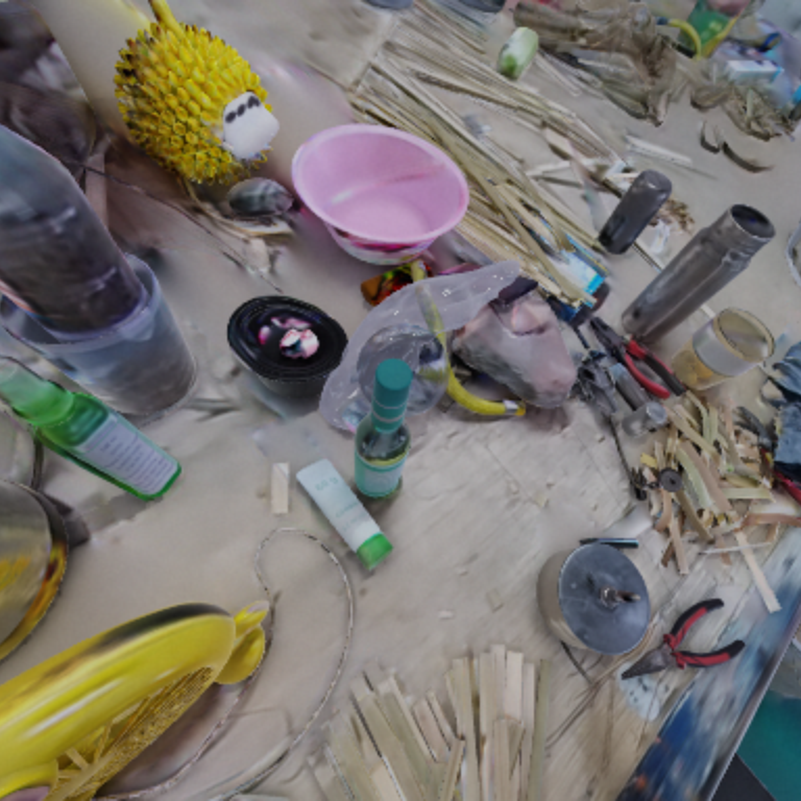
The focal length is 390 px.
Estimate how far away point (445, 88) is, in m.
0.86
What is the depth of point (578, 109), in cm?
94.3
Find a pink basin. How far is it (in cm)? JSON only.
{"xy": [420, 188], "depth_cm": 63.3}
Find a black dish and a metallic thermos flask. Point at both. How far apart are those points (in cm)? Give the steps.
Black dish: at (253, 318), depth ≈ 43.2 cm
Metallic thermos flask: at (737, 230), depth ≈ 46.3 cm
Gap across the image ≈ 56.8 cm
Depth gap = 46.3 − 43.2 = 3.1 cm
Straight-line distance = √(gap across the image² + depth gap²) = √(56.8² + 3.1²) = 56.9 cm
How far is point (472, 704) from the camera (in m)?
0.38
